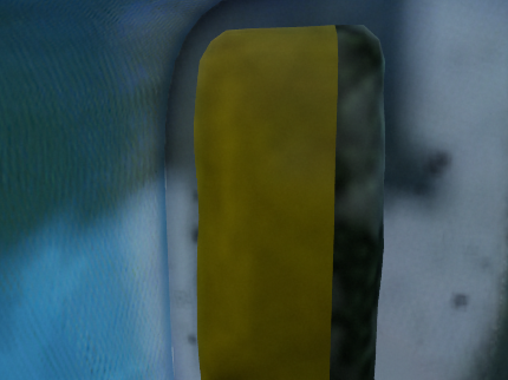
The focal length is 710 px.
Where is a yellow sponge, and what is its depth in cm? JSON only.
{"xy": [300, 268], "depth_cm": 8.2}
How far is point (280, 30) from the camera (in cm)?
7.9
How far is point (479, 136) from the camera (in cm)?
15.0
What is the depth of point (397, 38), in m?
0.151
